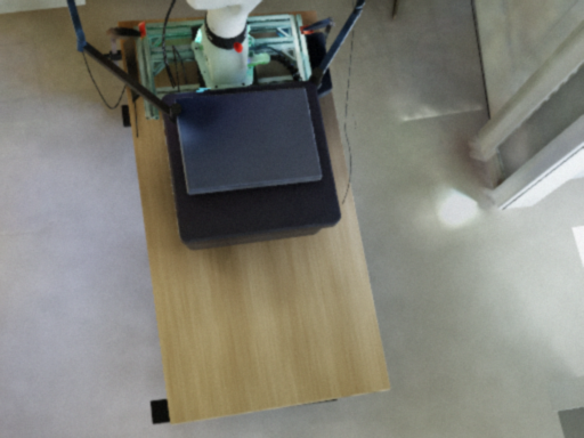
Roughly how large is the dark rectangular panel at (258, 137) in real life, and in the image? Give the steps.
Actual span ≈ 36.0 cm
Edges: (180, 146), (313, 132)
Span in the image = √((313 - 180)² + (146 - 132)²) = 134 px
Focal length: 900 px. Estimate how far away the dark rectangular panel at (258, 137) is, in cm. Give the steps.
Distance = focal length × actual span / span in the image = 900 × 36.0 / 134 = 241.8 cm
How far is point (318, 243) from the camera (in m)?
2.56
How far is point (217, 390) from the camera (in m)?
2.40
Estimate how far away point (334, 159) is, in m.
2.64
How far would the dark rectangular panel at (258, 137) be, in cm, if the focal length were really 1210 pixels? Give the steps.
Distance = focal length × actual span / span in the image = 1210 × 36.0 / 134 = 325.1 cm
